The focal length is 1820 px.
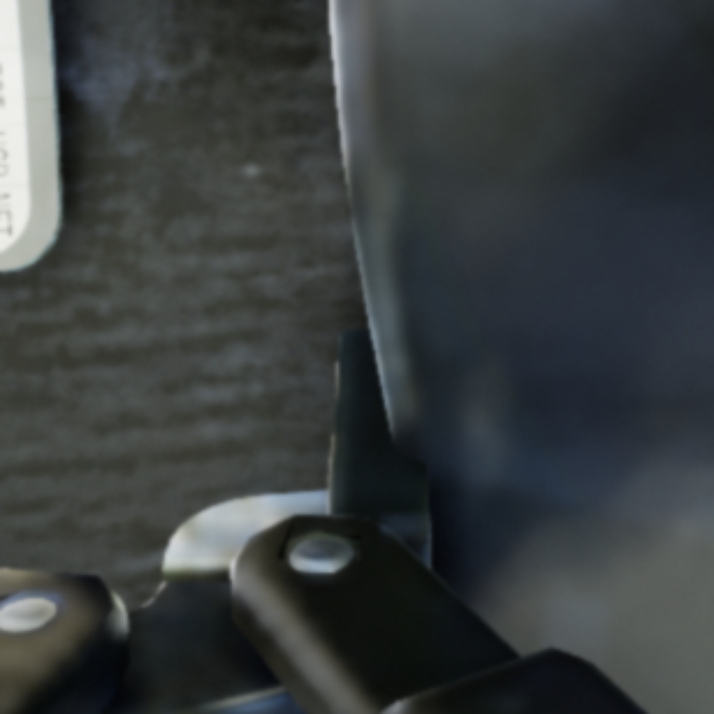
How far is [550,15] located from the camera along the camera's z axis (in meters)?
0.12

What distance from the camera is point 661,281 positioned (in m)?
0.13

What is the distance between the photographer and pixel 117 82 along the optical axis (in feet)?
0.68

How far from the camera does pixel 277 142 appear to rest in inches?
8.21

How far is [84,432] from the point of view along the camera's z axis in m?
0.22

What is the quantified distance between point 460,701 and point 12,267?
0.12 meters

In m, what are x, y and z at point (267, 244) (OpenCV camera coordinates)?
(-0.010, -0.013, 0.213)

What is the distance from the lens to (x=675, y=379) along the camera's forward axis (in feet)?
0.43

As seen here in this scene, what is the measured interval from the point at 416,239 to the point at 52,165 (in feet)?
0.27

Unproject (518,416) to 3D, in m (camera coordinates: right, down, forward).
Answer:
(0.012, 0.004, 0.135)

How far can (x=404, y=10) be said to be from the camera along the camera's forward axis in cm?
12.5

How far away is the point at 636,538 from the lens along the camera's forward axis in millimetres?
138

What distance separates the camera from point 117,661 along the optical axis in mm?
116

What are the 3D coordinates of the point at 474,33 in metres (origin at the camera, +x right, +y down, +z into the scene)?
(0.008, -0.022, 0.124)

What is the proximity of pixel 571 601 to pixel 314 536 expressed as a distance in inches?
1.07
